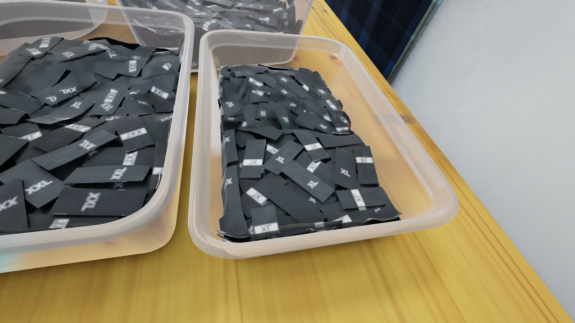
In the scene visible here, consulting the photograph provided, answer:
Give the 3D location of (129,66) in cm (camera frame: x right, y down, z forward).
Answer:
(-10.6, -6.4, 14.8)

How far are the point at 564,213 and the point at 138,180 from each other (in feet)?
0.726

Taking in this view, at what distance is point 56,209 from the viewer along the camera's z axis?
8.5 centimetres

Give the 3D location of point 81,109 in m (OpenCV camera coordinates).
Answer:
(-0.115, -0.029, 0.124)

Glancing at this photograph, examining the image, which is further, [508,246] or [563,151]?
[508,246]

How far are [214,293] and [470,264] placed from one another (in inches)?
5.74

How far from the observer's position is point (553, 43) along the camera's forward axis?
0.124 metres

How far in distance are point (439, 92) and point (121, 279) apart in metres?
0.255

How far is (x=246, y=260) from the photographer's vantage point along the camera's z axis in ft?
0.374

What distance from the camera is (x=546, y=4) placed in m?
0.126

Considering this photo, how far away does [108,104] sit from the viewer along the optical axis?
12.9 cm

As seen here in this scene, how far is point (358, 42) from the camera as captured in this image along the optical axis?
0.308 metres

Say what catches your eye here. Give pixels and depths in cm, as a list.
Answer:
- black xl labels (234,136): 13.5 cm

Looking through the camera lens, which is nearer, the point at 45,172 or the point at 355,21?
the point at 45,172

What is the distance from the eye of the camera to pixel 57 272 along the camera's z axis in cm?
9.9

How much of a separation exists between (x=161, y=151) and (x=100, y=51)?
0.340ft

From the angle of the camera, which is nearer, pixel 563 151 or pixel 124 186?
pixel 124 186

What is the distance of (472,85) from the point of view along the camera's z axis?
6.54 inches
